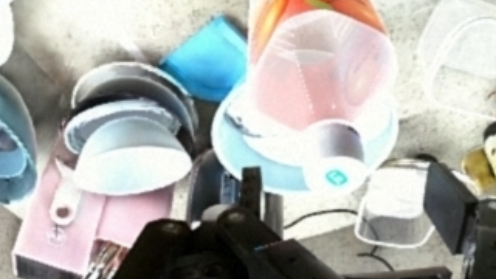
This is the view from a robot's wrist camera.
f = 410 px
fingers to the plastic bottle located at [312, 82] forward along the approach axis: 4.8 cm
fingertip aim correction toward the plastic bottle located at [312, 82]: 0.9 cm to the left / 3.1 cm up
